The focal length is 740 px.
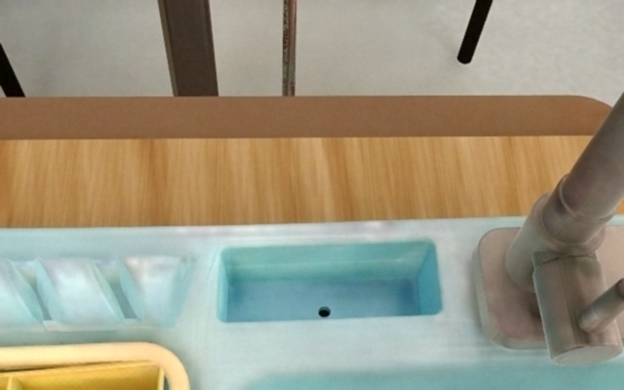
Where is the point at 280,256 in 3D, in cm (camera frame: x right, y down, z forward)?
(-1.4, 2.8, 33.3)

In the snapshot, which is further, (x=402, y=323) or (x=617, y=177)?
(x=402, y=323)

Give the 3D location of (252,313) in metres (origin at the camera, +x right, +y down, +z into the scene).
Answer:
(-0.028, 0.056, 0.346)

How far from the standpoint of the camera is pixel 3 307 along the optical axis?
285 millimetres

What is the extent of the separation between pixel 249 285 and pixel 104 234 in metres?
0.073

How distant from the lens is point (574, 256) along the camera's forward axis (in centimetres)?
26.9

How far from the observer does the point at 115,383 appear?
0.984 feet

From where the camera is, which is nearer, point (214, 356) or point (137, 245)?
point (214, 356)

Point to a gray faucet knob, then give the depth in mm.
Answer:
[565,312], 261 mm

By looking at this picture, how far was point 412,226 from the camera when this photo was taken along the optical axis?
1.085 feet

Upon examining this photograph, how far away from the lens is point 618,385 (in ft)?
1.053

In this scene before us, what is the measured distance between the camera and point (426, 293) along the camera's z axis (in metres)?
0.339

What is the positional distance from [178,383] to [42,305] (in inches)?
2.72

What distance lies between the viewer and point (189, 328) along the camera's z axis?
30.2cm

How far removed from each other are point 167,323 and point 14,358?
59mm

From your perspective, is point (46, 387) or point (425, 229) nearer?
point (46, 387)

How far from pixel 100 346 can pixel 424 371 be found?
0.130 meters

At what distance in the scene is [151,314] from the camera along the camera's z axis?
11.50 inches
